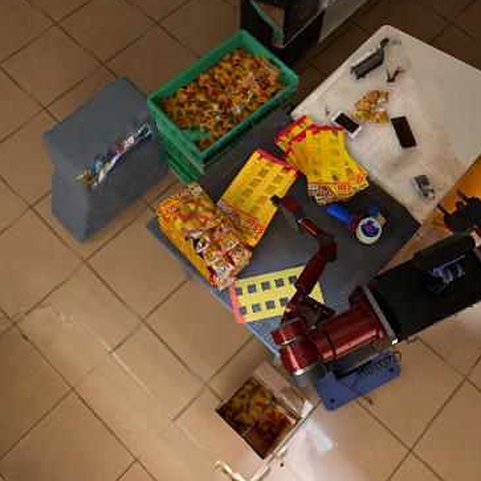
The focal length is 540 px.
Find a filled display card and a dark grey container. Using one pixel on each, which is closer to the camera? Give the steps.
Filled display card: pixel (202, 233), depth ≈ 190.8 cm
Dark grey container: pixel (89, 166), depth ≈ 252.6 cm
Comparison: 190.8 < 252.6
Closer to the camera: filled display card
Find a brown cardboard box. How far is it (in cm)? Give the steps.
Position in the image: (257, 415)
Opposite edges: (238, 435), (290, 383)
Apparent size = √((290 - 238)² + (435 - 383)²) = 74 px
Physical size ≈ 32.4 cm
Distance from the camera = focal length · physical size / apparent size = 540 · 32.4 / 74 = 236.4 cm
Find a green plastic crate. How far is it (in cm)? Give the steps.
Position in the image: (167, 127)
Opposite edges: (168, 140), (278, 59)
Apparent size = √((278 - 168)² + (140 - 59)²) = 137 px
Physical size ≈ 64.2 cm
Distance from the camera = focal length · physical size / apparent size = 540 · 64.2 / 137 = 253.1 cm
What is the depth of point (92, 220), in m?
2.778
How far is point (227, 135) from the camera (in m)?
2.353
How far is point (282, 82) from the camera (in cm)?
259.2
